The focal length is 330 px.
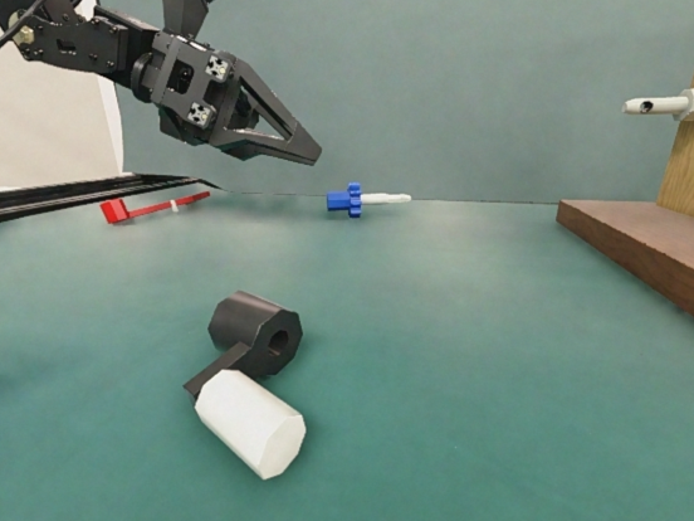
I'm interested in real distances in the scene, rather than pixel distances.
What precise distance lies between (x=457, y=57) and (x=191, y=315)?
1.248 ft

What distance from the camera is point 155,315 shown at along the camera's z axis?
150 millimetres

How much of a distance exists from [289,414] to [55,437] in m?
0.068

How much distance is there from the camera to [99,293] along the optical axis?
0.560 ft

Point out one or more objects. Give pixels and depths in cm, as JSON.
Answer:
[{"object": "blue pinion", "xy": [335, 203], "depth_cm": 30.5}, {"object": "crank", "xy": [236, 324], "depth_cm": 10.6}]

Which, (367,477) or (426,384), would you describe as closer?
(367,477)

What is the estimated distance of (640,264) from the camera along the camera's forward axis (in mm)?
177

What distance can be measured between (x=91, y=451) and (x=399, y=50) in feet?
1.413

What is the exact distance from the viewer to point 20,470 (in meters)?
0.081

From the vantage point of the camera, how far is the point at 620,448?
0.287 feet

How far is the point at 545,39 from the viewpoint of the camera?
0.331 metres

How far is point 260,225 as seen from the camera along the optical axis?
296 millimetres

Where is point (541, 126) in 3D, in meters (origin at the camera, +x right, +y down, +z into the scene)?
(0.211, -0.147, 0.355)

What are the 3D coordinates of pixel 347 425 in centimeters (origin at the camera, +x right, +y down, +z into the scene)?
(0.0, 4.6, 9.4)

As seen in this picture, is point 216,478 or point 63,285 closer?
point 216,478

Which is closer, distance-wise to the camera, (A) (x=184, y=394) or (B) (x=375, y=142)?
(A) (x=184, y=394)

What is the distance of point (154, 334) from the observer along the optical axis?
0.445ft

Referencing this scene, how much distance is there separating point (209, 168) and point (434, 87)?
33.5cm
